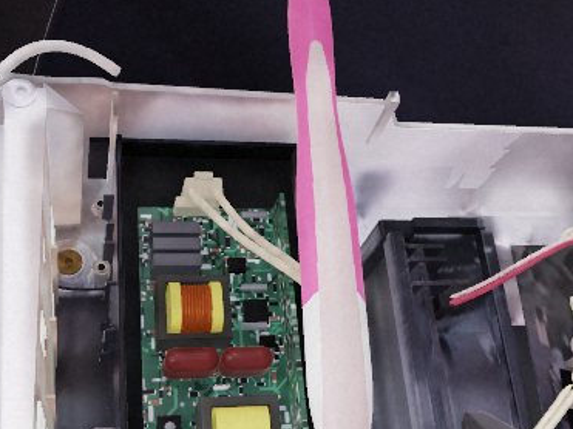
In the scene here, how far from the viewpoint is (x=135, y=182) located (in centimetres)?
30.0

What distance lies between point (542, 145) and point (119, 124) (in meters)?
0.157

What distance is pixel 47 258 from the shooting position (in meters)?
0.244

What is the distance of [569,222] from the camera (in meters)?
0.362

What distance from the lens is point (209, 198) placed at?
0.288 meters

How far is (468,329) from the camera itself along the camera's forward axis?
24.8 cm

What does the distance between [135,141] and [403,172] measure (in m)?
0.104

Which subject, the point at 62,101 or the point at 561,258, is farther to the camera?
the point at 561,258

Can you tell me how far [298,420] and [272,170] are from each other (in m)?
0.091

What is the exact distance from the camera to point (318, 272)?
0.153 meters

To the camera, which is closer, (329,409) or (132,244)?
(329,409)

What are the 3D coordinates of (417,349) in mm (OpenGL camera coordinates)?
(34, -35, -235)

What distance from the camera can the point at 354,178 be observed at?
1.111 ft

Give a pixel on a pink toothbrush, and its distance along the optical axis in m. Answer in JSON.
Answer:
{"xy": [342, 378], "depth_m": 0.145}

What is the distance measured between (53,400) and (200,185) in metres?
0.082

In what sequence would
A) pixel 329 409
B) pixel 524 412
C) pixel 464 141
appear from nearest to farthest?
1. pixel 329 409
2. pixel 524 412
3. pixel 464 141

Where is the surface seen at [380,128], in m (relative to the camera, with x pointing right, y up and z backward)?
(0.033, 0.030, -0.311)

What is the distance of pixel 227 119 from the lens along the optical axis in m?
0.299
